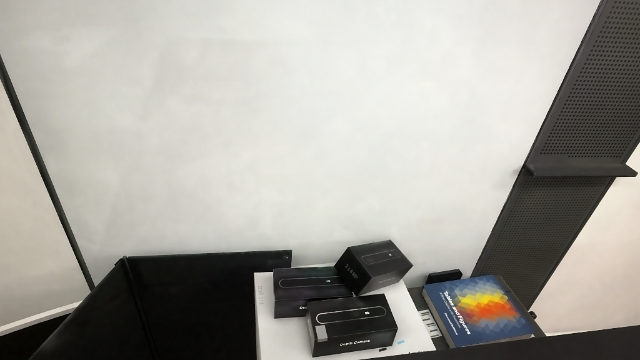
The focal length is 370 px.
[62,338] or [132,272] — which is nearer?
[62,338]

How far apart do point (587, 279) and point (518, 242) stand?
1.374 feet

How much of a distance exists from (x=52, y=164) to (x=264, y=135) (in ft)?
1.567

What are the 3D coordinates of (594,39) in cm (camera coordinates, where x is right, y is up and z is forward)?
(60.6, 30.9, 81.4)

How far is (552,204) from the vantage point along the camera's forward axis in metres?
1.103

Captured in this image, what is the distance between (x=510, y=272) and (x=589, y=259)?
0.938ft

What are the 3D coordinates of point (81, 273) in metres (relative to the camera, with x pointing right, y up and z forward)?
(-0.667, -0.261, 1.032)

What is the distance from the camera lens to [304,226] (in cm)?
103.3

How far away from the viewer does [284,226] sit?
102.3 cm

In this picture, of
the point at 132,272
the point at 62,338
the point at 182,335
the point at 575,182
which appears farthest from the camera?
the point at 182,335

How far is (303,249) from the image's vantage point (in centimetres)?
108.4

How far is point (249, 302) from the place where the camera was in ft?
3.723

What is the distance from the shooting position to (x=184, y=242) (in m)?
1.012

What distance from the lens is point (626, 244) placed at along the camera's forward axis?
4.145ft

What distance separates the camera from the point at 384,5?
2.364 feet

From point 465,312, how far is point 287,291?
1.683 ft

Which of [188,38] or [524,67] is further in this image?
[524,67]

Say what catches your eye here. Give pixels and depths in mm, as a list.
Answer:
- small black box (362,265): 918 mm
